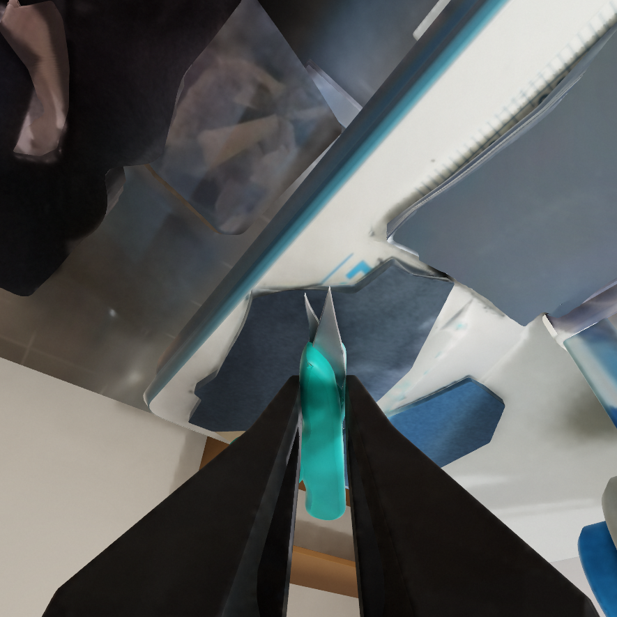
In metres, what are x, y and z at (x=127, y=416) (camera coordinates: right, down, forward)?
(-0.779, 0.463, 1.646)

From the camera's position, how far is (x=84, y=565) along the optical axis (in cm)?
129.0

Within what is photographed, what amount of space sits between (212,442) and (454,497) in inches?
71.60

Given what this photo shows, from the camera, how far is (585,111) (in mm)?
110

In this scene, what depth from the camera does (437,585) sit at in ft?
0.136

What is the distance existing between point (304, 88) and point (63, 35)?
1.051ft

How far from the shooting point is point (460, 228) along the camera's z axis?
138mm

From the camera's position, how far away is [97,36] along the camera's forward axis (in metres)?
0.331

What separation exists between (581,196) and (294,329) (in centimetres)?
12.9

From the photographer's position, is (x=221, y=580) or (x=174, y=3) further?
(x=174, y=3)

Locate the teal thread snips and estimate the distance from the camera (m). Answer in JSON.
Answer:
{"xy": [323, 405], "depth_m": 0.109}

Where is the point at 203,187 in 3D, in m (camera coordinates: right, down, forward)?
(-0.176, -0.204, 0.628)

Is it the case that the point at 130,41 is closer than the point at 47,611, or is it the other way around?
the point at 47,611

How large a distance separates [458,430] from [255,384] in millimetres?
141

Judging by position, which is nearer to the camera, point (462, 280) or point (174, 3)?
point (462, 280)

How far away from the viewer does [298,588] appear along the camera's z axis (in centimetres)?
168.5

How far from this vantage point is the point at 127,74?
354 millimetres

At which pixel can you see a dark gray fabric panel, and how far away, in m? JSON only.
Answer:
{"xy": [562, 226], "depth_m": 0.136}

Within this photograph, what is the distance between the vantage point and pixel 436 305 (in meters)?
0.174
